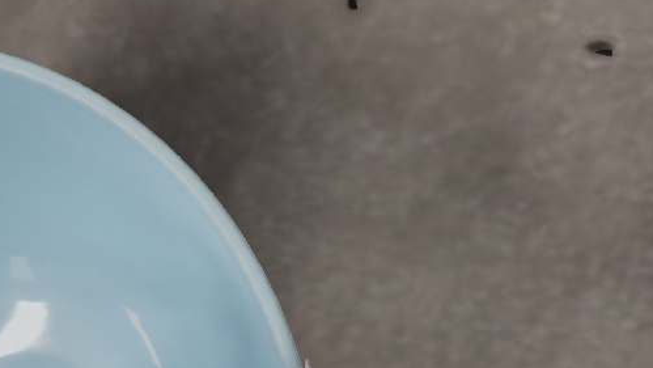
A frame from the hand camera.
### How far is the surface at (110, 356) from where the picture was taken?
6.8in, roughly.

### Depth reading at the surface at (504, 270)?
7.9in, roughly.

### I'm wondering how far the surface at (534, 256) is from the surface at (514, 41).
I'd say 1.7in.

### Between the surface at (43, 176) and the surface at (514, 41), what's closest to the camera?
The surface at (43, 176), I think.

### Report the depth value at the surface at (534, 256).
7.9in, roughly.

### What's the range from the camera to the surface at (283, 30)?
Approximately 8.3in.

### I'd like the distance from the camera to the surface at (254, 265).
Roughly 4.6in from the viewpoint.

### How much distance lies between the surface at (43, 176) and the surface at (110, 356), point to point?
Estimated: 1.4in.

